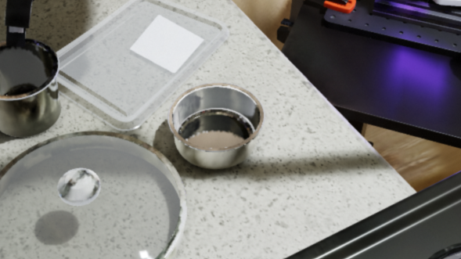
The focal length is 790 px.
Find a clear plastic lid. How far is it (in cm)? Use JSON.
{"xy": [156, 52], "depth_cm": 103.3}
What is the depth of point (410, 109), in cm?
107.2
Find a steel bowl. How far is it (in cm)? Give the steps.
Position in the image: (236, 117)
Opposite edges: (168, 125), (262, 125)
Size in pixels = 262 − 168 = 94 px
Actual size ≈ 10.7 cm
Distance from the camera = focal length × actual size / size in pixels = 790 × 10.7 / 94 = 89.9 cm
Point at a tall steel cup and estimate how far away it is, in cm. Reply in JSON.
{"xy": [12, 89], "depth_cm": 100.5}
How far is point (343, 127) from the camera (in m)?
0.944
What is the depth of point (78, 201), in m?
0.807
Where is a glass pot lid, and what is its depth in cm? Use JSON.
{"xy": [63, 250], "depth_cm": 80.4}
